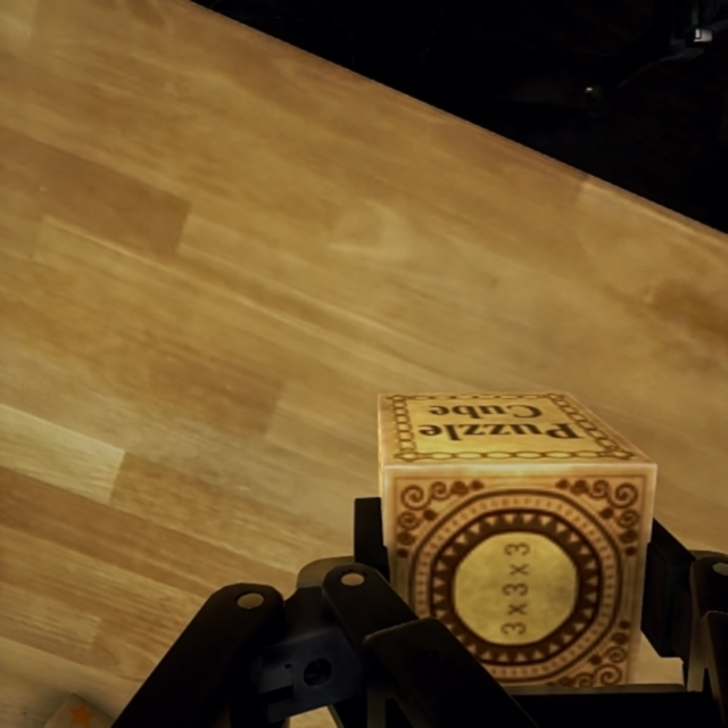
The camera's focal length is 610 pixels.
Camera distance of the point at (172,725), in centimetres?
8.1 centimeters.
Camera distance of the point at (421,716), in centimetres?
7.9 centimeters.
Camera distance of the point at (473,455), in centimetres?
13.4 centimeters.
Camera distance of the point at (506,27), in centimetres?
89.7 centimeters.
